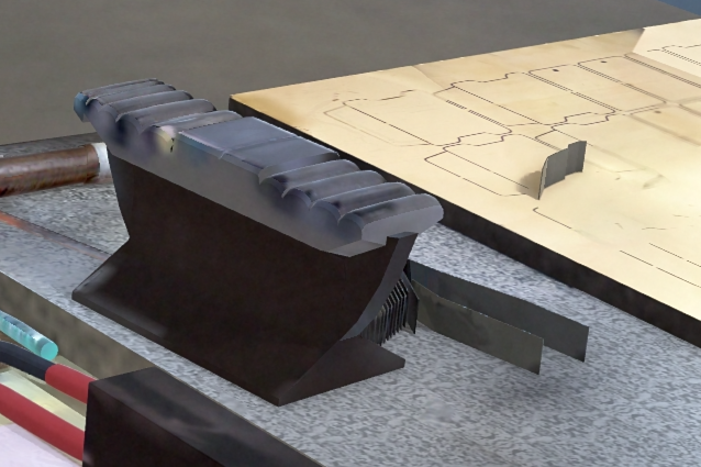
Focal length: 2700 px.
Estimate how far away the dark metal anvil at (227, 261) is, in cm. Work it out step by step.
Physical size ≈ 15.1 cm
Edge pixels: (186, 359), (283, 129)
Apparent size = sqrt((283 - 186)^2 + (359 - 129)^2) = 250 px
Distance from the camera = focal length * physical size / apparent size = 2700 * 15.1 / 250 = 163.1 cm
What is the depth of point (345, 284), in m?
1.57
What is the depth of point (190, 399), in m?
1.43
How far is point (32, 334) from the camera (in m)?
1.68
